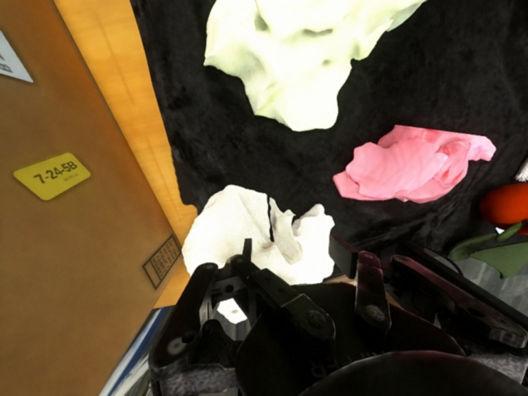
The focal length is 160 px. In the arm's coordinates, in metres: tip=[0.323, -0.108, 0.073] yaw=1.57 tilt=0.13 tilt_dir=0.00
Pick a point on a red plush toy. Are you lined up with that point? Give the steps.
Red plush toy: pixel (509, 221)
Going straight down, the gripper lands at: (283, 224)
Offset right in the picture ≈ 0.344 m
Offset up in the picture ≈ -0.019 m
Picture right, in the arm's axes = (cos(yaw), sin(yaw)) = (cos(1.57), sin(1.57)) = (0.001, 1.000)
Picture up, in the arm's axes = (-sin(yaw), cos(yaw)) = (-1.000, 0.001)
Move = offset right × picture right + offset up × picture up = 0.344 × (0.001, 1.000) + (-0.019) × (-1.000, 0.001) = (0.019, 0.344) m
Goal = tip + move = (0.323, -0.108) + (0.019, 0.344) = (0.342, 0.236) m
Length of the move = √(0.019² + 0.344²) = 0.345 m
Lined up (within 0.02 m)? 0.345 ≥ 0.02, so no
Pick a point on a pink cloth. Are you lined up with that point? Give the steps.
Pink cloth: pixel (446, 157)
Going straight down, the gripper lands at: (283, 224)
Offset right in the picture ≈ 0.252 m
Offset up in the picture ≈ 0.074 m
Picture right, in the arm's axes = (cos(yaw), sin(yaw)) = (cos(1.57), sin(1.57)) = (0.001, 1.000)
Picture up, in the arm's axes = (-sin(yaw), cos(yaw)) = (-1.000, 0.001)
Move = offset right × picture right + offset up × picture up = 0.252 × (0.001, 1.000) + 0.074 × (-1.000, 0.001) = (-0.074, 0.252) m
Goal = tip + move = (0.323, -0.108) + (-0.074, 0.252) = (0.249, 0.144) m
Length of the move = √((-0.074)² + 0.252²) = 0.263 m
Lined up (within 0.02 m)? 0.263 ≥ 0.02, so no
